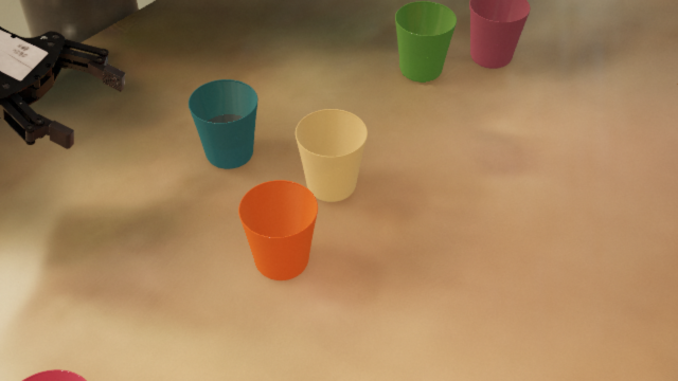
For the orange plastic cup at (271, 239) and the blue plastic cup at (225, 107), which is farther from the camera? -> The blue plastic cup.
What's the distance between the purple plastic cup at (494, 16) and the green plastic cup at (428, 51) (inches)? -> 5.6 inches.
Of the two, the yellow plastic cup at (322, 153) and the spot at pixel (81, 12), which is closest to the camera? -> The yellow plastic cup at (322, 153).
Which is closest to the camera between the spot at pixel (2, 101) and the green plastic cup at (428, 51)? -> The spot at pixel (2, 101).
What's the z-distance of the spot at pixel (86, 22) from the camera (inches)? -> 46.2 inches.
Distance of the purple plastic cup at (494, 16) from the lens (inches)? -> 43.7 inches.
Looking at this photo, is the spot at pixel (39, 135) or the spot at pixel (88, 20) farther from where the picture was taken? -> The spot at pixel (88, 20).
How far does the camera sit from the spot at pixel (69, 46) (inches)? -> 27.7 inches.
